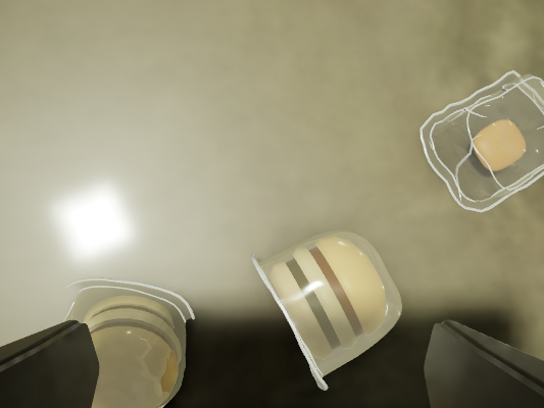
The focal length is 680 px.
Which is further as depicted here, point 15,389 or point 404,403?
point 404,403

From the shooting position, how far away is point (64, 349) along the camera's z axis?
87 millimetres

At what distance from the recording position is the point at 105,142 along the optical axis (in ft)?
0.626

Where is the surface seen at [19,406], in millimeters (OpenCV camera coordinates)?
(-27, 22, 73)

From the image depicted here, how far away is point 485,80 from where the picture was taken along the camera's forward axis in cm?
20.5

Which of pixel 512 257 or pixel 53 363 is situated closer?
pixel 53 363

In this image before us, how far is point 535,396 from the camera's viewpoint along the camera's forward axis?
2.41 inches

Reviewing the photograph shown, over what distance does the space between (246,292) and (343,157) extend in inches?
1.89

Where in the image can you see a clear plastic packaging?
(487, 143)

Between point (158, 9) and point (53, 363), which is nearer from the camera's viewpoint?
point (53, 363)

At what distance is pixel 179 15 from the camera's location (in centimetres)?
19.6

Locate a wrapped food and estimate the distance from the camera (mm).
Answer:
[364,302], 163 mm

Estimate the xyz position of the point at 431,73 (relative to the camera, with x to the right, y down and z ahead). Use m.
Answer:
(0.048, -0.039, 0.203)

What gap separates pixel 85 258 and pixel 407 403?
0.328 feet

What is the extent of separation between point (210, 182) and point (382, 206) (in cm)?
5.0

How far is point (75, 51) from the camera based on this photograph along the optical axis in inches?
7.56

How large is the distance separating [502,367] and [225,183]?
131 mm

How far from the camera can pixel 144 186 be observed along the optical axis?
191mm

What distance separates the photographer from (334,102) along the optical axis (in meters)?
0.199
